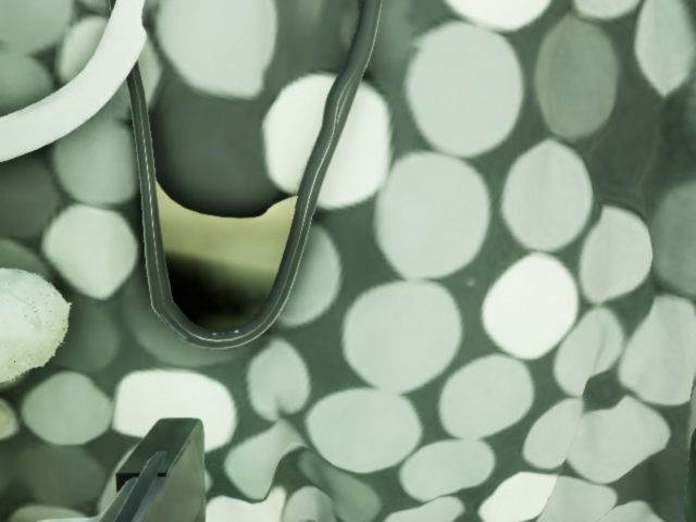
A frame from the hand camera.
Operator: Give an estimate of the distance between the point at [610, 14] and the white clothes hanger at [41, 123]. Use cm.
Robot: 19.8 cm or so.
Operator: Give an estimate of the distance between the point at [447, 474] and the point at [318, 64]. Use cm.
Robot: 17.7 cm or so.
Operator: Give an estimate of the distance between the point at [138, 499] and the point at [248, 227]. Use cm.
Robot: 14.5 cm or so.
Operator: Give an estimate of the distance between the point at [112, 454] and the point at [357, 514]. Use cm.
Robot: 10.6 cm or so.
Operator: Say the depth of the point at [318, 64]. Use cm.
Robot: Maybe 22.6 cm.
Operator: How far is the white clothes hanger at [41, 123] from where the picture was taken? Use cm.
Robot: 19.9 cm.
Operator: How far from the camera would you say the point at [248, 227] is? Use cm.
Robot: 22.7 cm, roughly.
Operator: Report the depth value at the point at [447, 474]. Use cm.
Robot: Looks like 29.7 cm.
